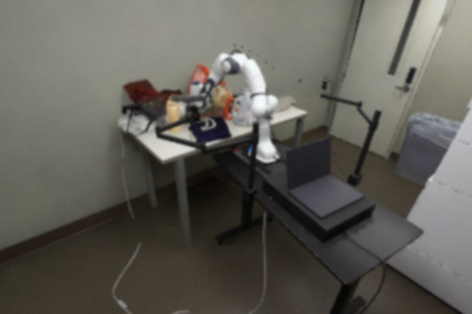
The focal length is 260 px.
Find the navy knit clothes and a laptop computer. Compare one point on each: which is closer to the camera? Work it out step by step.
Navy knit clothes: pixel (211, 131), depth ≈ 192.9 cm
Laptop computer: pixel (303, 178), depth ≈ 142.1 cm
Depths: 142.1 < 192.9
Closer: laptop computer
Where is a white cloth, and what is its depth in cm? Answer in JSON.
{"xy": [134, 127], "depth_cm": 203.2}
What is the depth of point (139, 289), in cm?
192.6
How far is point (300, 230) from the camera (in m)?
1.295
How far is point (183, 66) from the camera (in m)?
2.307
